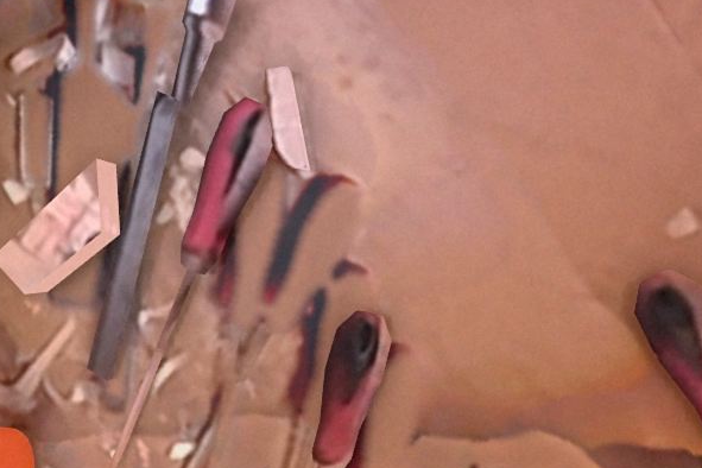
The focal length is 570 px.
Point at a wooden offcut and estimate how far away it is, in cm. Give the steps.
Pixel: (35, 266)
Edge pixels: (15, 284), (117, 187)
Span in pixels = √((117 - 15)² + (284 - 187)²) = 141 px
Real span ≈ 5.0 cm
Depth = focal length · real span / span in pixels = 570 · 5.0 / 141 = 20.2 cm
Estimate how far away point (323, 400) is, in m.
0.194
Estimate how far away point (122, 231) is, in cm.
20.0
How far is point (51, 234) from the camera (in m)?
0.200
